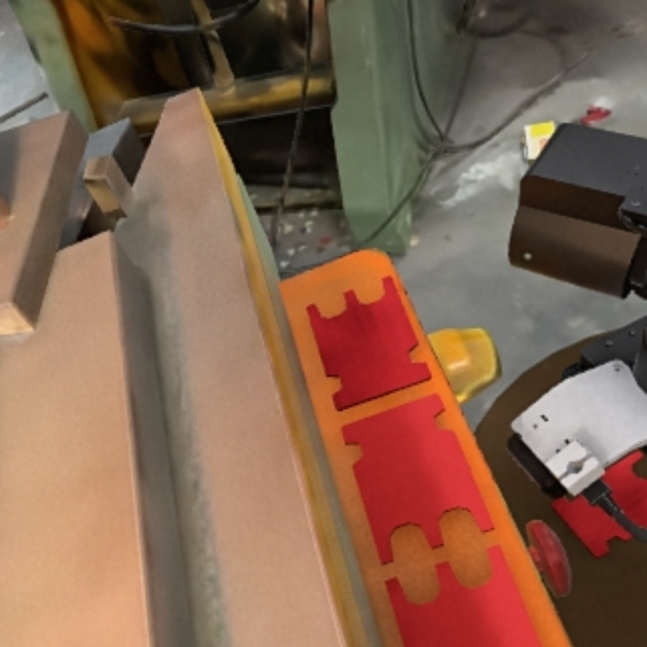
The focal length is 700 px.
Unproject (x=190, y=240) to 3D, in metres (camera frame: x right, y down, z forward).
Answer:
(-0.058, -0.034, 0.310)

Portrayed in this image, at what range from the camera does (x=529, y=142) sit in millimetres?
1489

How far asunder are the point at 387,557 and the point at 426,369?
0.324 ft

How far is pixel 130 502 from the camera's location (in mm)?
195

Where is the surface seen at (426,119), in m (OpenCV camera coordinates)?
(0.216, -0.423, 1.606)

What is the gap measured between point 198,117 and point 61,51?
1208 mm

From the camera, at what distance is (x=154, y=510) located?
20.5 cm

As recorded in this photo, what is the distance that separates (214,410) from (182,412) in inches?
0.50

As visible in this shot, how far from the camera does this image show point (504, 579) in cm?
27.3

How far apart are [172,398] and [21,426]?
53mm

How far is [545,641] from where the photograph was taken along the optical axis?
0.839 feet

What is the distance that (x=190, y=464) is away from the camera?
0.234 meters

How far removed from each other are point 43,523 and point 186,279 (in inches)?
4.95

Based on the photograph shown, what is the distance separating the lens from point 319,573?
0.196 metres

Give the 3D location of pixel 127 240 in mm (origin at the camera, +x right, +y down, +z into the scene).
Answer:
(-88, -36, 323)

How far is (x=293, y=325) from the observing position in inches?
15.62

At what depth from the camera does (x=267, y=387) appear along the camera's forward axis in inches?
9.70
